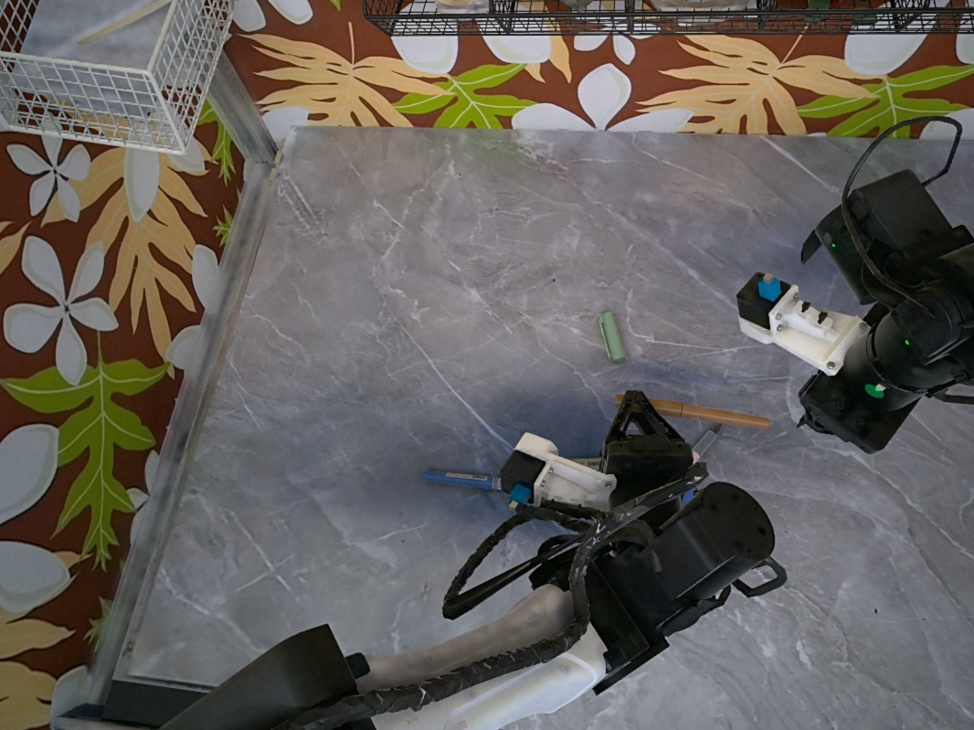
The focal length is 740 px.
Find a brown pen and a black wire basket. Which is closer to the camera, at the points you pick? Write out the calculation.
Brown pen: pixel (742, 419), depth ≈ 64.0 cm
Black wire basket: pixel (766, 14), depth ≈ 56.1 cm
Depths: 56.1 < 64.0
Answer: black wire basket
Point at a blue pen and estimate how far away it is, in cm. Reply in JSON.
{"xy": [476, 481], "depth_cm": 75.6}
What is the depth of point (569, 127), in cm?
95.0
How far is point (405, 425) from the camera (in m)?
0.803
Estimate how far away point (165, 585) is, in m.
0.759
